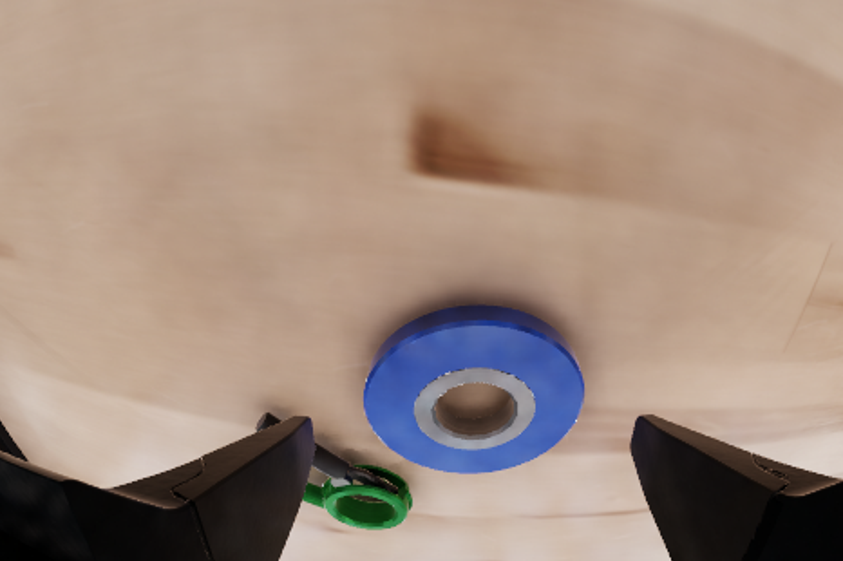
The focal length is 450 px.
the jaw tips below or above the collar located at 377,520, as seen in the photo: Above
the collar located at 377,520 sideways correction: Left 3.4 cm
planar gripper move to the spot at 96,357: Left 13.9 cm, up 0.4 cm
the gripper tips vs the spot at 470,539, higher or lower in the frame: Higher
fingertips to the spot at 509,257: Right 0.7 cm, up 4.3 cm, forward 1.2 cm
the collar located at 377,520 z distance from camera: 15.7 cm
